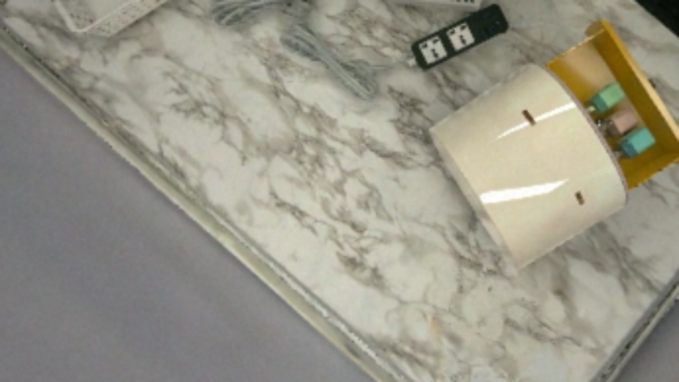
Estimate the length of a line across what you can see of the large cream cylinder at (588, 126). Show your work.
Actual size ≈ 30.0 cm
Opposite edges: (468, 202), (655, 85)
Size in the image = sqrt((655 - 468)^2 + (202 - 85)^2) = 221 px
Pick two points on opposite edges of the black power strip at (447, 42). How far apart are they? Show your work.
Actual size ≈ 16.8 cm
Opposite edges: (409, 62), (503, 15)
Size in the image = sqrt((503 - 409)^2 + (62 - 15)^2) = 105 px
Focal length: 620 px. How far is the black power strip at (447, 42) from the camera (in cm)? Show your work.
Distance from the camera = focal length * actual size / size in the image = 620 * 16.8 / 105 = 99.2 cm
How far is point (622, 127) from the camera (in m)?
0.867
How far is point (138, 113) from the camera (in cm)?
98.6
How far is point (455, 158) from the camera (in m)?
0.759
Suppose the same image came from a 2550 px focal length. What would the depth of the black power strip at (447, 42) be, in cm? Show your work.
Distance from the camera = focal length * actual size / size in the image = 2550 * 16.8 / 105 = 408.0 cm
